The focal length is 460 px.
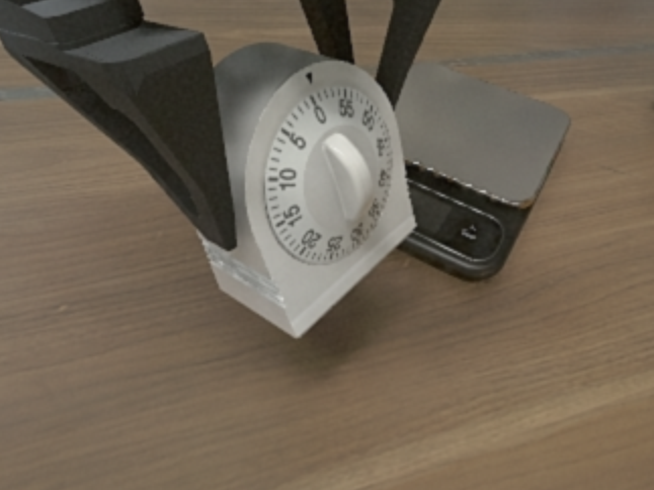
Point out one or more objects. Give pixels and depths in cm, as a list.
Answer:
- white timer (304, 154): 14.9 cm

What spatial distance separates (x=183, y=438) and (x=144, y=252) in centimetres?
11.9

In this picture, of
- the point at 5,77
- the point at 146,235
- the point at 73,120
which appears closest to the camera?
the point at 146,235

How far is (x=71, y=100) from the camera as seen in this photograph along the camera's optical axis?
0.132 meters

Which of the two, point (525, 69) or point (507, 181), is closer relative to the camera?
point (507, 181)

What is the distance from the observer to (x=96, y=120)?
0.136 metres

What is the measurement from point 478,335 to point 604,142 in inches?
10.33

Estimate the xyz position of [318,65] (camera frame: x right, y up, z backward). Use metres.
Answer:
(-0.002, 0.057, -0.148)

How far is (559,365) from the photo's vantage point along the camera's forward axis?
0.818 feet

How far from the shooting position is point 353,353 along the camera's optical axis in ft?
0.814

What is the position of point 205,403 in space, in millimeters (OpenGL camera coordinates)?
(-57, -76, -226)

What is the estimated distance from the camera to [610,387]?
242mm

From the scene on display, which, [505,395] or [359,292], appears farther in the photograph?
[359,292]

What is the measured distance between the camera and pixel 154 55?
0.300 ft

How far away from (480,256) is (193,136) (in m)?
0.213

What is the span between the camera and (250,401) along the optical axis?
0.228m

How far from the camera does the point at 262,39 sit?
19.34 inches

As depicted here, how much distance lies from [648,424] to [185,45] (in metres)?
0.270
